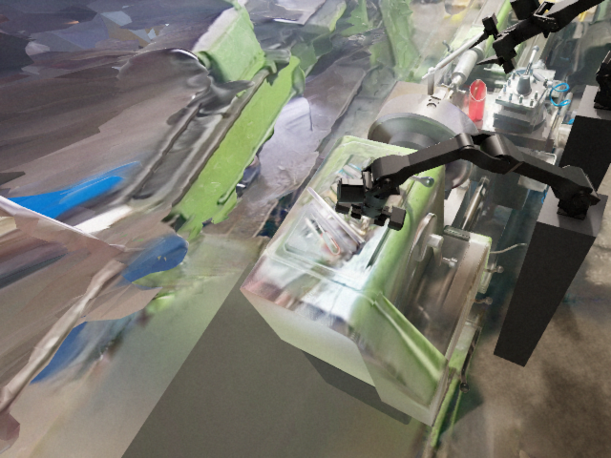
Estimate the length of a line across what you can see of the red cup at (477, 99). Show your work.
Physical size ≈ 16.5 cm
Opposite edges: (477, 79), (477, 121)
Apparent size = 121 - 79 = 42 px
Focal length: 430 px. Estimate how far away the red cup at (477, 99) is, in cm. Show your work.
Distance = focal length · physical size / apparent size = 430 · 16.5 / 42 = 168.9 cm
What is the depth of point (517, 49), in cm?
197.2
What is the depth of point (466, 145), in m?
0.927
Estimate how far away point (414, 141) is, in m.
1.472
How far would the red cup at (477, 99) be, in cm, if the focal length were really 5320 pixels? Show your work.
Distance = focal length · physical size / apparent size = 5320 · 16.5 / 42 = 2090.0 cm
